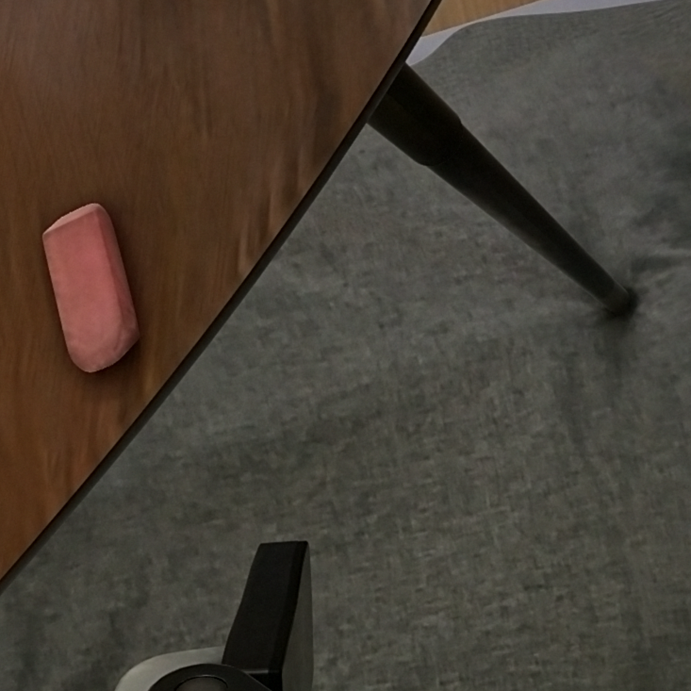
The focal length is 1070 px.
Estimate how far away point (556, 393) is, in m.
0.795
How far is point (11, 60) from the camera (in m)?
0.375
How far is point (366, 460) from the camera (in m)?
0.833
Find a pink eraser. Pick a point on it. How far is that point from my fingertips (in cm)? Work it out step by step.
Where the fingertips would meet: pixel (590, 567), depth ≈ 16.7 cm
Pink eraser: pixel (76, 274), depth ≈ 33.3 cm
Forward = object depth - fingertip depth = 33.3 - 16.7 = 16.6 cm
Right of the fingertips ≈ -13.1 cm
Down from the fingertips ≈ -6.5 cm
Straight-line distance = sqrt(forward^2 + right^2 + down^2) = sqrt(16.6^2 + (-13.1)^2 + (-6.5)^2) = 22.1 cm
